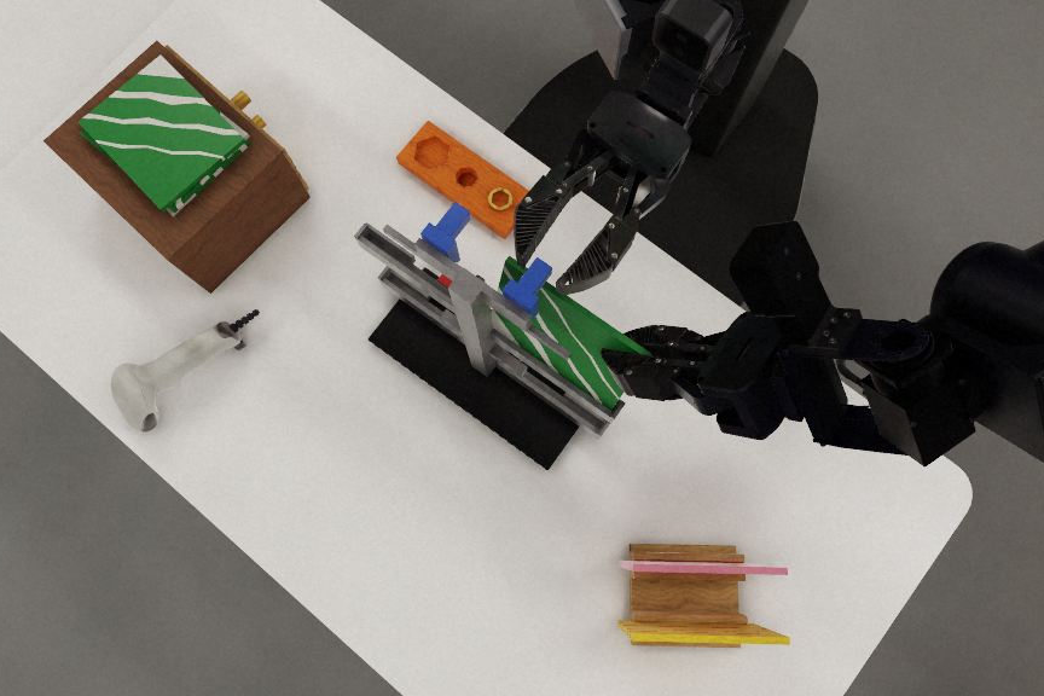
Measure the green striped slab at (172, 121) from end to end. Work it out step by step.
Real span ≈ 12.0 cm
Edges: (122, 169), (200, 95)
Span in the image = √((200 − 122)² + (169 − 95)²) = 108 px
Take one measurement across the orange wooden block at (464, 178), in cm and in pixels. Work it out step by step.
Real span ≈ 6.8 cm
Edges: (449, 200), (480, 157)
Span in the image = √((480 − 449)² + (200 − 157)²) = 53 px
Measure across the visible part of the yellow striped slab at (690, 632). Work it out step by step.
Real span ≈ 15.8 cm
Edges: (621, 630), (784, 635)
Span in the image = √((784 − 621)² + (635 − 630)²) = 163 px
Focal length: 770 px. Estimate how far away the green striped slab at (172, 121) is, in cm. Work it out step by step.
Distance from the camera = focal length × real span ÷ span in the image = 770 × 12.0 ÷ 108 = 85.6 cm
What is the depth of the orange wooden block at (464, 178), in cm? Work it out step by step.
Distance from the camera = focal length × real span ÷ span in the image = 770 × 6.8 ÷ 53 = 98.8 cm
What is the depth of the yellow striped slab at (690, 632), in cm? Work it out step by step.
Distance from the camera = focal length × real span ÷ span in the image = 770 × 15.8 ÷ 163 = 74.6 cm
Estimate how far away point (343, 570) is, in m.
0.890
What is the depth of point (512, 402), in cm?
91.7
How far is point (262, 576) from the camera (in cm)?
162.1
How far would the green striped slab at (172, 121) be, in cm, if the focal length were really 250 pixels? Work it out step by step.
Distance from the camera = focal length × real span ÷ span in the image = 250 × 12.0 ÷ 108 = 27.8 cm
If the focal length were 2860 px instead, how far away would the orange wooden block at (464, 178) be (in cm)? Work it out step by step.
Distance from the camera = focal length × real span ÷ span in the image = 2860 × 6.8 ÷ 53 = 366.9 cm
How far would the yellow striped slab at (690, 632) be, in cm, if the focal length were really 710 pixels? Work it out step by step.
Distance from the camera = focal length × real span ÷ span in the image = 710 × 15.8 ÷ 163 = 68.8 cm
